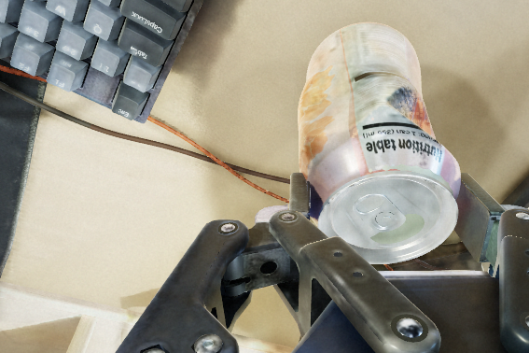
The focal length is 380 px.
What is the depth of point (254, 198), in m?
0.37
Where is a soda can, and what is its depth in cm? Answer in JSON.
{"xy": [366, 108], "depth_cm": 14.5}
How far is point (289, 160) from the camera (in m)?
0.33
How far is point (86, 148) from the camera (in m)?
0.32
